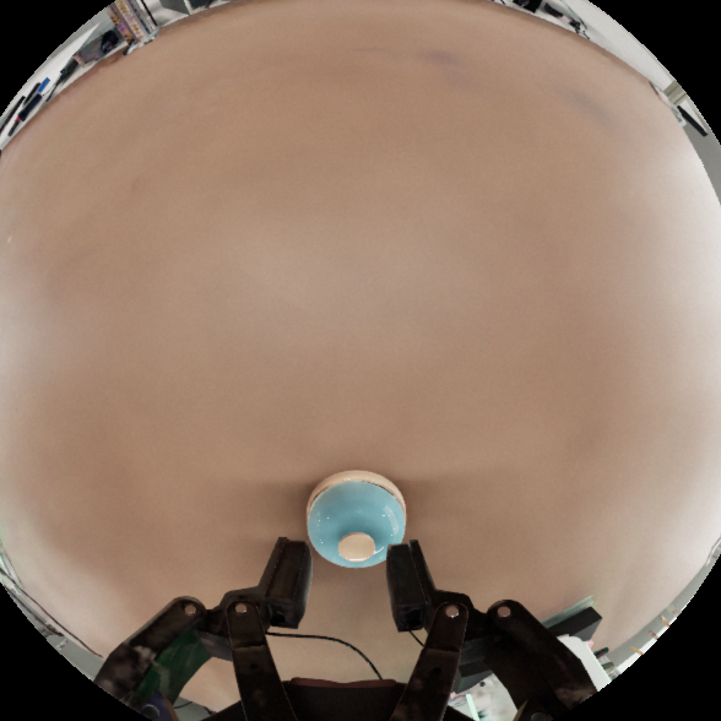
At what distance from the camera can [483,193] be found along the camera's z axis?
18.1 centimetres

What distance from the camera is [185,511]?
0.174m

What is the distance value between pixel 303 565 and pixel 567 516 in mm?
217

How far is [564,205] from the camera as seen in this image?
0.182 meters

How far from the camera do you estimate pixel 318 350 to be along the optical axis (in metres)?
0.177

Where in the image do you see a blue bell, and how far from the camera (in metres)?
[337, 514], 0.144 metres

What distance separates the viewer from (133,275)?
17.5 cm

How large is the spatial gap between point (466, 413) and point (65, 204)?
1.525ft

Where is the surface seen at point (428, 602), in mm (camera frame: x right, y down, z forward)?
(27, 95, 84)

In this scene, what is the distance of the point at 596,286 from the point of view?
0.597ft

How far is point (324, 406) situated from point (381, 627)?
20.4 cm

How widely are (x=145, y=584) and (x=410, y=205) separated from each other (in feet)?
1.361

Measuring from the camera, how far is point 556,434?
17.9cm

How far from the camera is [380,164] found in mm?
180

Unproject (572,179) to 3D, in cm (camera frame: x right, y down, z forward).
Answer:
(20.1, -16.6, 18.3)
